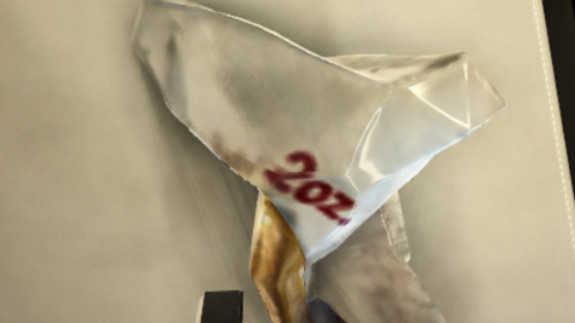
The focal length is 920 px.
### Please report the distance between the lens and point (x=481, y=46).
18.7 cm

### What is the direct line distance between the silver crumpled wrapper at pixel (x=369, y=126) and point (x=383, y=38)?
4.2 cm

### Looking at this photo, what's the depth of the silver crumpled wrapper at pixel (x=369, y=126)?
14.9 cm

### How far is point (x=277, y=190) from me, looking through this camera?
15.5 cm

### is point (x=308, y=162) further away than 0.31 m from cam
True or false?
False

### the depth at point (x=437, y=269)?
20.9 cm

